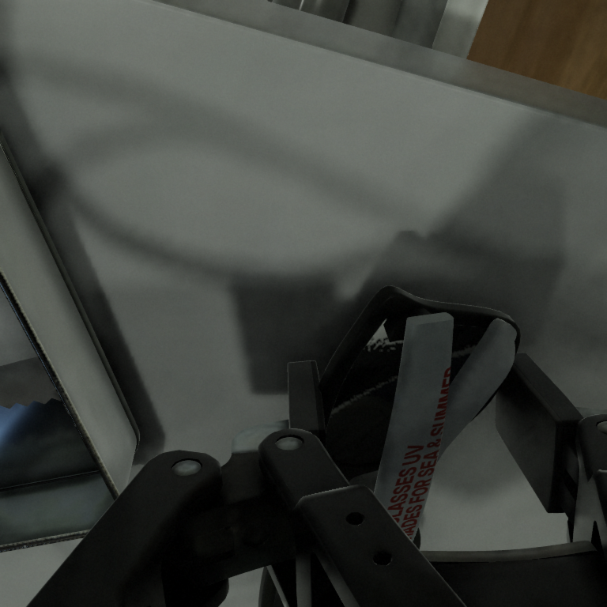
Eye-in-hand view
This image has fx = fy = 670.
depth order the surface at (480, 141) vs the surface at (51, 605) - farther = surface at (480, 141)
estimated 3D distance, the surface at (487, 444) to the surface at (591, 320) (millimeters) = 48
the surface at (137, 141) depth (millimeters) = 140
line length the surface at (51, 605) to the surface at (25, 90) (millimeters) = 96
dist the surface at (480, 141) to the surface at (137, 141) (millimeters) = 73
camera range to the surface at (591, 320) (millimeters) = 172
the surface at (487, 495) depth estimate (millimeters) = 208
